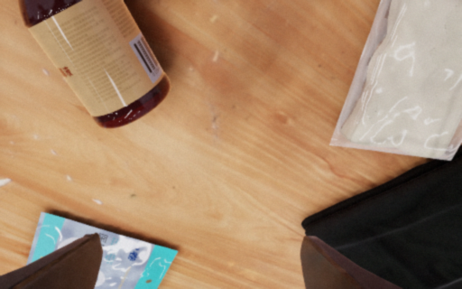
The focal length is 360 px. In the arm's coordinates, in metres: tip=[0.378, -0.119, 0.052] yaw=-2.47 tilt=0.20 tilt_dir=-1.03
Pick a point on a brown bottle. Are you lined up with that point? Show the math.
Brown bottle: at (99, 56)
Going straight down, the gripper lands at: (206, 115)
Gap right in the picture ≈ -0.046 m
Gap up in the picture ≈ 0.051 m
Picture right, in the arm's axes = (cos(yaw), sin(yaw)) = (cos(-2.47), sin(-2.47)) = (-0.783, -0.622)
Picture up, in the arm's axes = (-sin(yaw), cos(yaw)) = (0.622, -0.783)
Move = gap right × picture right + gap up × picture up = -0.046 × (-0.783, -0.622) + 0.051 × (0.622, -0.783) = (0.068, -0.011) m
Goal = tip + move = (0.378, -0.119) + (0.068, -0.011) = (0.446, -0.130) m
Distance to move = √(0.068² + (-0.011)²) = 0.069 m
Lined up (within 0.02 m)? 0.069 ≥ 0.02, so no
